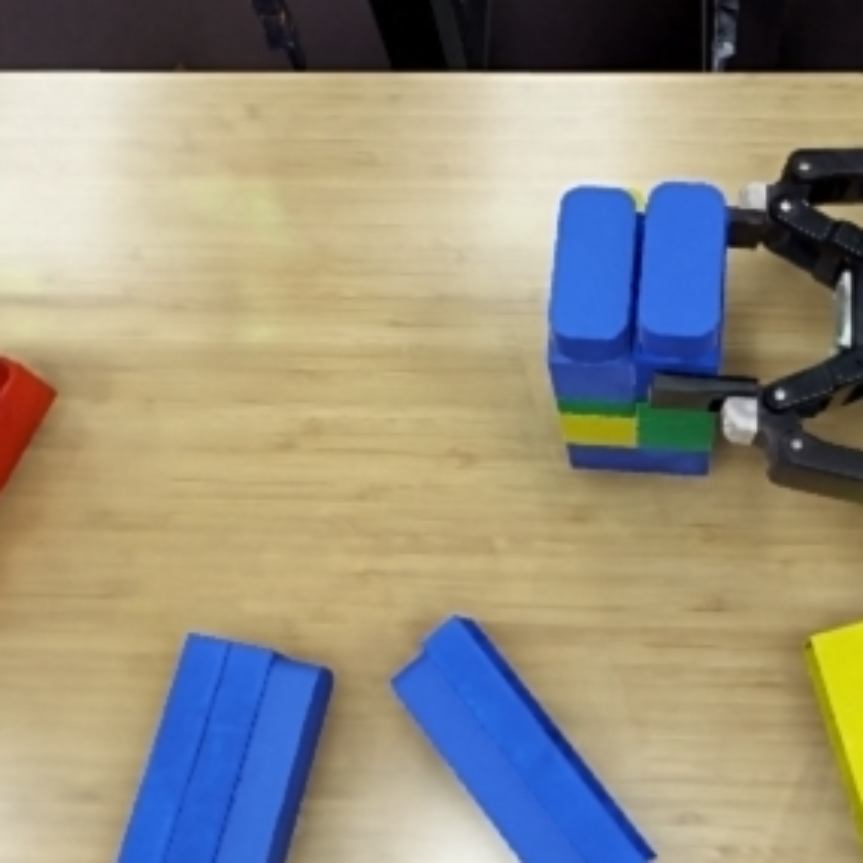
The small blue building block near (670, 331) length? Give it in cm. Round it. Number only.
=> 7
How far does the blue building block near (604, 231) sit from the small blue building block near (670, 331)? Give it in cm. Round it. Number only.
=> 5
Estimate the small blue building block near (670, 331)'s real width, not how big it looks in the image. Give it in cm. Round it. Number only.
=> 3
